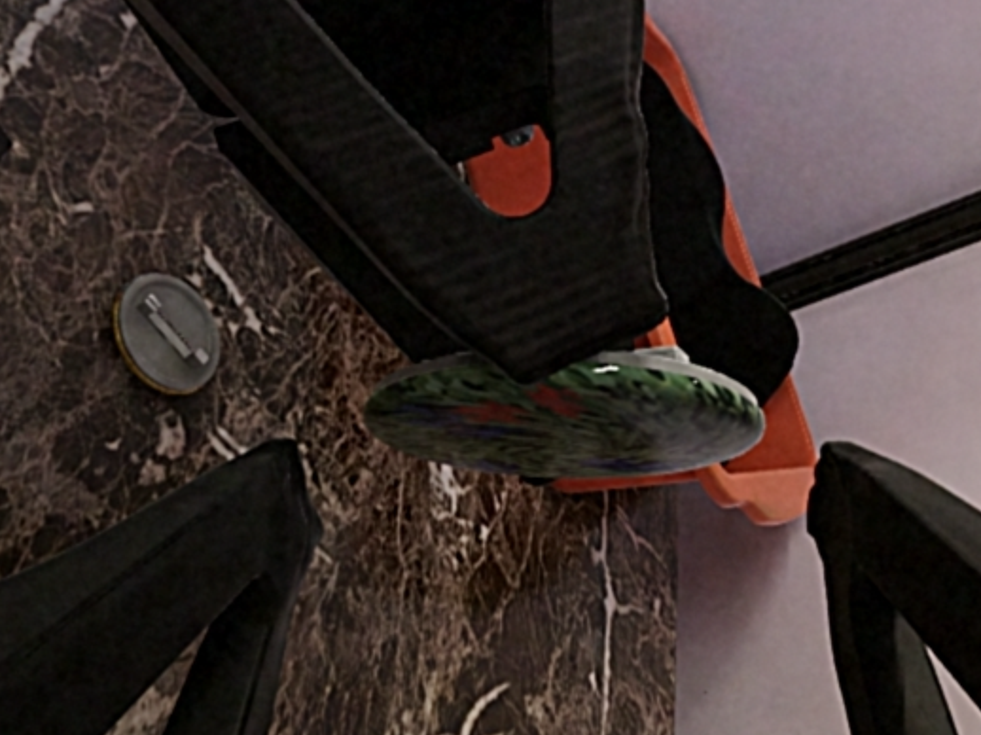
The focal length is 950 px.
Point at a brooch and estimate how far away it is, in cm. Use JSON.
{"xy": [618, 438], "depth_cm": 9.8}
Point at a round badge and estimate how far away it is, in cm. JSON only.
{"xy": [186, 358], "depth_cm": 33.0}
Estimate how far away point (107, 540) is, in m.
0.072
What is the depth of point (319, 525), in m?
0.107
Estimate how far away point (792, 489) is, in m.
0.599
